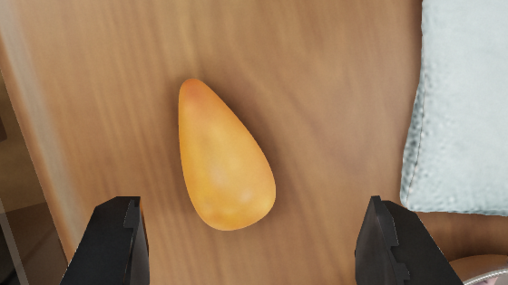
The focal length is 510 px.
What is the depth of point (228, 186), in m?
0.18
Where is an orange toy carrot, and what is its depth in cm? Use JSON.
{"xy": [237, 201], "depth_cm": 17.6}
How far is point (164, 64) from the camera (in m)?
0.20
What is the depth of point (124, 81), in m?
0.20
